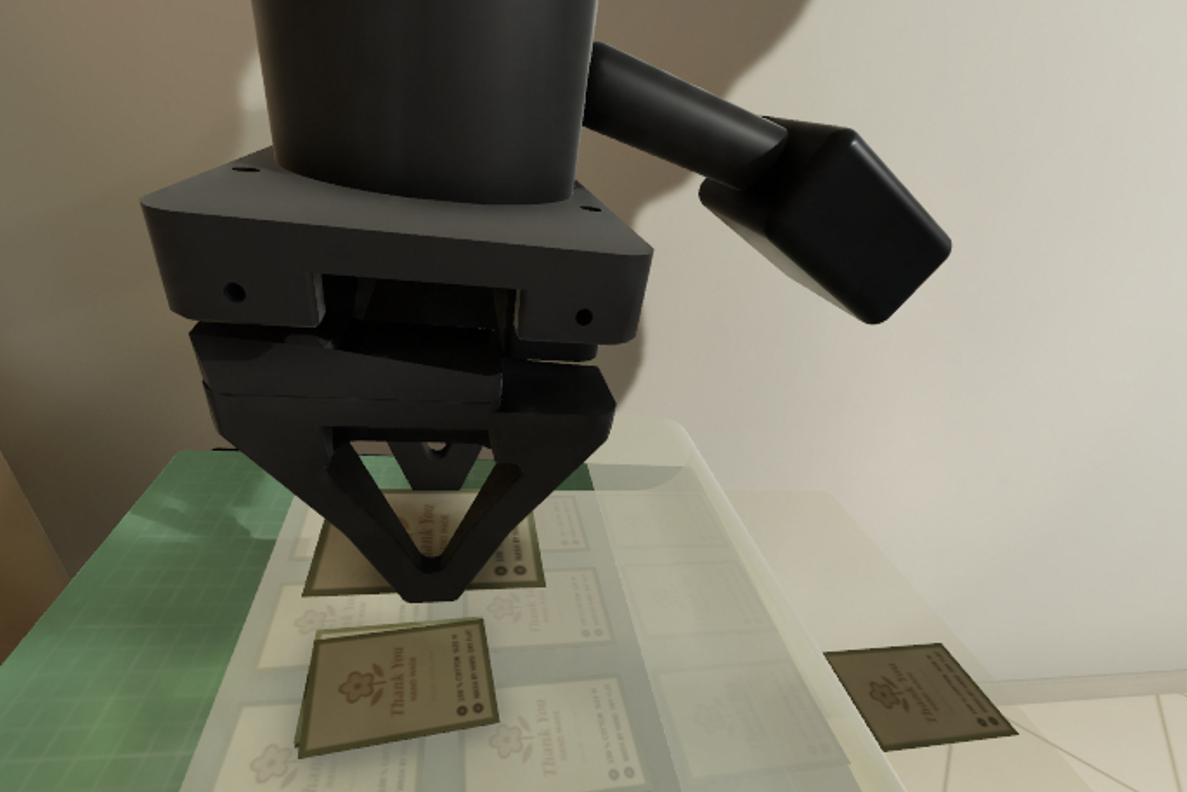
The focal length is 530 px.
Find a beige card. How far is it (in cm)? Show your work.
Position in the image: (435, 680)
Edge pixels: (305, 699), (492, 670)
Size in pixels = √((492 - 305)² + (699 - 670)²) = 189 px
Actual size ≈ 6.5 cm
Distance from the camera = focal length · actual size / size in pixels = 530 · 6.5 / 189 = 18.2 cm
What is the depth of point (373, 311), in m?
0.145
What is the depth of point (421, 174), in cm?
8.2
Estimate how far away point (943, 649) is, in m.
0.242
